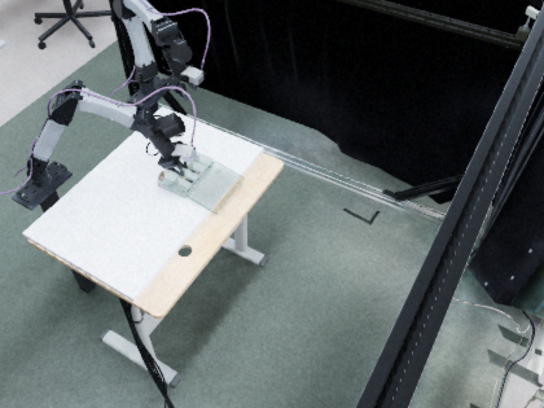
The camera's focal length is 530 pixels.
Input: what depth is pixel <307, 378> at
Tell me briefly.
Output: The camera is 217 centimeters from pixel <307, 378>.
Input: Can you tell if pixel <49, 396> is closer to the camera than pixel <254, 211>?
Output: Yes
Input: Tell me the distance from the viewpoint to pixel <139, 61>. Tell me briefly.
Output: The camera is 208 centimeters from pixel <139, 61>.
